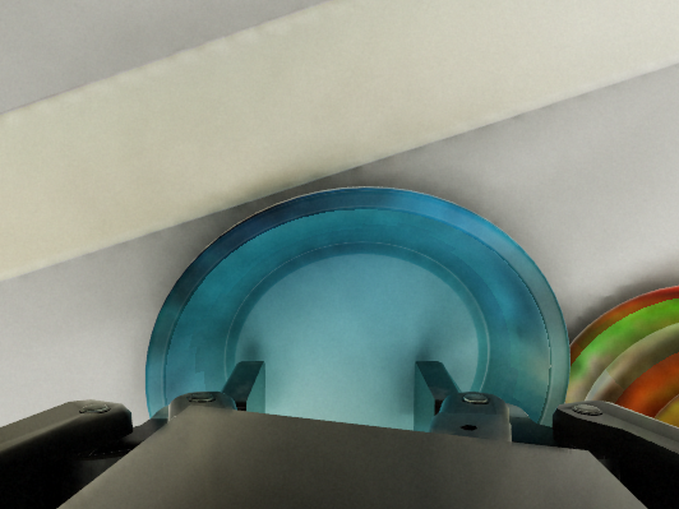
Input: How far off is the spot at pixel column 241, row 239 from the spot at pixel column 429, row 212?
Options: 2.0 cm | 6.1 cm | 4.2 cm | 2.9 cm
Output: 4.2 cm
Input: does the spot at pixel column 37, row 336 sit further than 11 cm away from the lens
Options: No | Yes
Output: Yes
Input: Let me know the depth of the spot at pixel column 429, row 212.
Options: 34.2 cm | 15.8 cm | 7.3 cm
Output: 15.8 cm
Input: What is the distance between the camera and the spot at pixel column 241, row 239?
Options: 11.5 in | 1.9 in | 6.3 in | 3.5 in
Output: 6.3 in
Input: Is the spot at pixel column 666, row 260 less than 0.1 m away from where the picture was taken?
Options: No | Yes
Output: No
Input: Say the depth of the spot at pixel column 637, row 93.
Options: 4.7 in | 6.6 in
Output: 6.6 in
